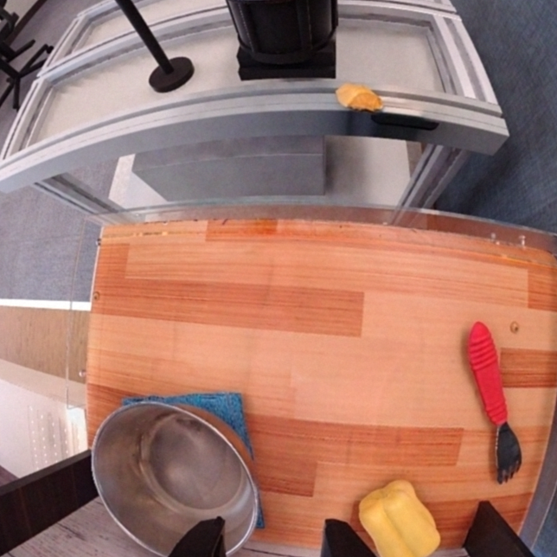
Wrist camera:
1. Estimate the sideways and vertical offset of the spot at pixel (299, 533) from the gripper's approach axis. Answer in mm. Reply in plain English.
The gripper should go 17 millimeters right and 62 millimeters down.
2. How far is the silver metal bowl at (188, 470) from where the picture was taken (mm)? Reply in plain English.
Maybe 210 millimeters.
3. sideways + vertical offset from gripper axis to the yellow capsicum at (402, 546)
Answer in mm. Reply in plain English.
Go 81 millimeters right and 46 millimeters down.
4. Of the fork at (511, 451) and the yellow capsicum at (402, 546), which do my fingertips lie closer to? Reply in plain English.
That's the yellow capsicum.
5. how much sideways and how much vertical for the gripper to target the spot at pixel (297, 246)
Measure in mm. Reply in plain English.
You'd go 14 millimeters right and 156 millimeters up.
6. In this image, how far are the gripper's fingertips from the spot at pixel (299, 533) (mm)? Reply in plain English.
About 113 millimeters.
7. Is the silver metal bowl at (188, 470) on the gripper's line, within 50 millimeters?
no
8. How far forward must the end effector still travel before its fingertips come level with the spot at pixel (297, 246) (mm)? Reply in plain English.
91 millimeters forward.
